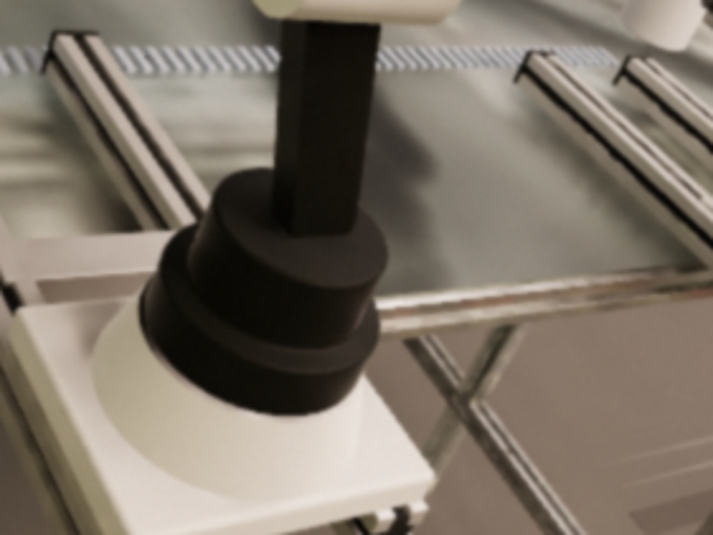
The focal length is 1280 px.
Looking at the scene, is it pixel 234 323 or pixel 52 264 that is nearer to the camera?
pixel 234 323

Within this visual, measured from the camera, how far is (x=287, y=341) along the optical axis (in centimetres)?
47.6

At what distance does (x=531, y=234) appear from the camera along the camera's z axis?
33.88 inches

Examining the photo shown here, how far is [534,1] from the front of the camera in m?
1.198

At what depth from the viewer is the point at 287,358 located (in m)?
0.475

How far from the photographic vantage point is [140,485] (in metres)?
0.479

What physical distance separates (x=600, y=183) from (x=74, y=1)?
1.328ft

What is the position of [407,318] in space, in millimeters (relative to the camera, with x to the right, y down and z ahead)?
(30, 30, 777)

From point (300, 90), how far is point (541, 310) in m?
0.453

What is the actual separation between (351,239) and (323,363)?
0.159ft

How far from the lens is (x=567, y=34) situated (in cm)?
116.4

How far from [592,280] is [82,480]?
45.5 cm

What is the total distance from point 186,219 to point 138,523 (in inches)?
8.63

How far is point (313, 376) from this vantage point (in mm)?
478

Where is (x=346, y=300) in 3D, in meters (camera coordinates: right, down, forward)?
(-0.004, 0.012, 0.473)

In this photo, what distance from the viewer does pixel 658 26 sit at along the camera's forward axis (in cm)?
120.1

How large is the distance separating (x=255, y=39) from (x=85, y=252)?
0.366m

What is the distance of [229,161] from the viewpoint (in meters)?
0.789

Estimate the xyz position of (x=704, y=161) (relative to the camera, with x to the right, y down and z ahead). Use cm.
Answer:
(27.7, -8.5, 102.6)
